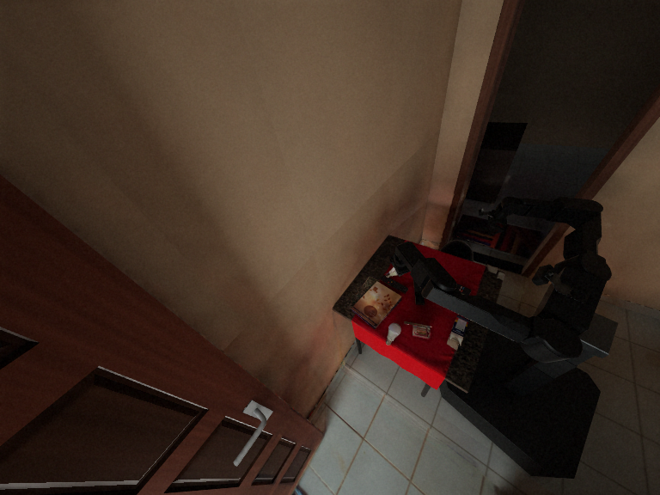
Euclidean the magazine at pixel (386,297)–the red tablecloth at pixel (430,357) (centimeters) = 34
the magazine at pixel (386,297)/the red tablecloth at pixel (430,357) closer to camera = red tablecloth
distance camera to the surface at (161,491) (centimeters) = 48
range to the surface at (465,27) (centimeters) = 124
measured depth of the surface at (284,448) (centimeters) = 97
the surface at (239,235) depth (centimeters) = 59
closer one (the surface at (155,205), the surface at (498,418)) = surface at (155,205)
estimated depth of the surface at (585,226) (centimeters) = 97
